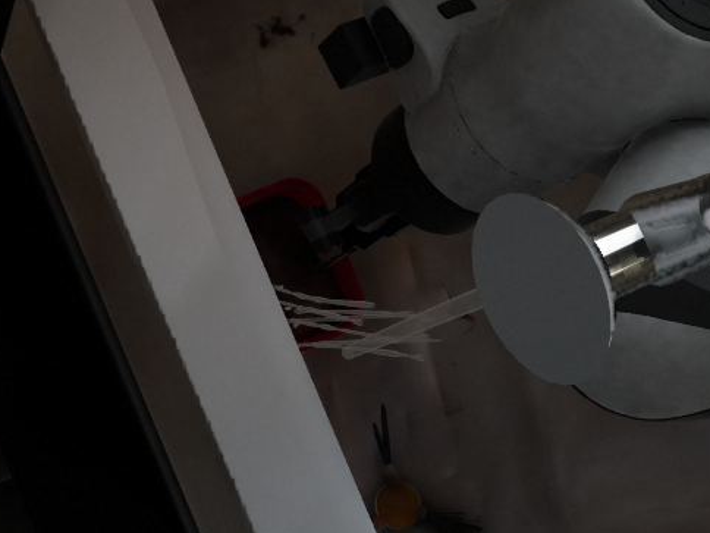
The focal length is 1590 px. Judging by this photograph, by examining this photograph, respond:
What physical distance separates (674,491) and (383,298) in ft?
0.703

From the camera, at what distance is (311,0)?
3.277 ft

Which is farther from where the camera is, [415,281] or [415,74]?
[415,281]

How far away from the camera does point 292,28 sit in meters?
0.998

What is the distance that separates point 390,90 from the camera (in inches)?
40.08

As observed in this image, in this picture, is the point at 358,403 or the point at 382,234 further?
the point at 358,403

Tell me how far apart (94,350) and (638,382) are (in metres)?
0.257

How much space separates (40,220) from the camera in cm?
75.1

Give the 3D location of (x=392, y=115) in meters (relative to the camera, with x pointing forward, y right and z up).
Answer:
(0.815, 0.019, 0.078)

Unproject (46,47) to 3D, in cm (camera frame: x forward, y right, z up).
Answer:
(60.7, -11.8, 8.4)

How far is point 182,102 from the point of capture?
63.0cm

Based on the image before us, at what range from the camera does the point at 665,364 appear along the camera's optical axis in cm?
64.6

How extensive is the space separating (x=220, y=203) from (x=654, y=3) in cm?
19.3

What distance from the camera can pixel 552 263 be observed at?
39.7 centimetres

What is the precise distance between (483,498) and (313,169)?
23.1cm

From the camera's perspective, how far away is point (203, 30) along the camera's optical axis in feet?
3.182

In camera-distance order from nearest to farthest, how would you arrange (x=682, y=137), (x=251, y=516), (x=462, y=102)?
1. (x=251, y=516)
2. (x=682, y=137)
3. (x=462, y=102)
